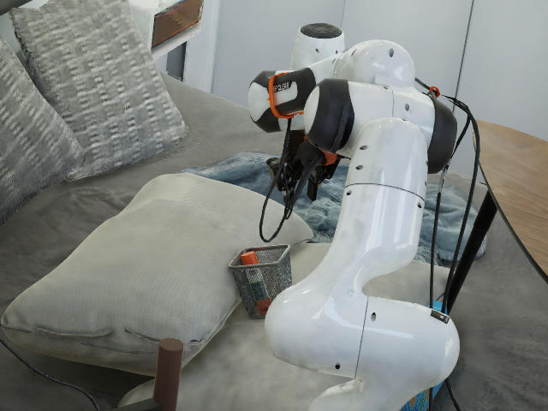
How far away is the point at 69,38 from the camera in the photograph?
3.993m

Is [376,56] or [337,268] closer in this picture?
[337,268]

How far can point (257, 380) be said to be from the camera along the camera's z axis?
3.045 m

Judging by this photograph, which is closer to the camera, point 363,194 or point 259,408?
point 363,194

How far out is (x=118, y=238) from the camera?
10.663ft

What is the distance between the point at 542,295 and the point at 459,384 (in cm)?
43.8

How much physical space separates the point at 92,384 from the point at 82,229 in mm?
608

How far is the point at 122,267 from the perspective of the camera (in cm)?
313.6

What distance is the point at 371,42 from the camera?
8.414ft

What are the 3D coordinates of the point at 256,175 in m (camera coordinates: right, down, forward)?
(-0.040, -0.067, 4.037)

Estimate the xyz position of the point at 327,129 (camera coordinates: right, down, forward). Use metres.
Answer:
(0.073, -0.104, 2.446)

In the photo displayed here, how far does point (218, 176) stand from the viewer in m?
4.029

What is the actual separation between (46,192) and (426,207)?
2.746 ft

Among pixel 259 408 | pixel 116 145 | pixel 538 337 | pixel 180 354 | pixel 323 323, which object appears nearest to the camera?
pixel 180 354

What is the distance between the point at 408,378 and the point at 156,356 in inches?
31.82

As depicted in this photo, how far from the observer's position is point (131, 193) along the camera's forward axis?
3.925 m

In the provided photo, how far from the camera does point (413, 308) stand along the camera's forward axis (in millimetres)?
2328
